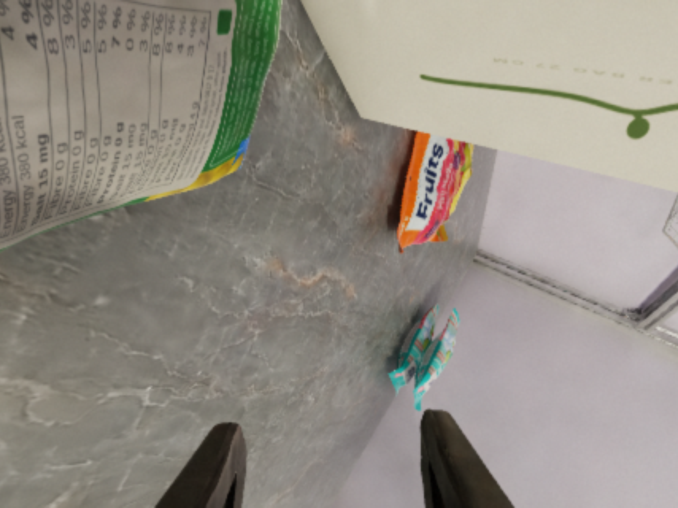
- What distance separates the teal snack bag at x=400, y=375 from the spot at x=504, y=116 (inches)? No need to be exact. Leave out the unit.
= 20
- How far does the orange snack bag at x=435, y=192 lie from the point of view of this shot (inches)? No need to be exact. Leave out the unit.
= 15
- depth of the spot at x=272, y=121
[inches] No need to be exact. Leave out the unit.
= 8
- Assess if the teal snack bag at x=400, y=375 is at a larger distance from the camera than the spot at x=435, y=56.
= Yes.
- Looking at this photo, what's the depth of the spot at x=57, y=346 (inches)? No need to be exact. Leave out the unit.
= 6
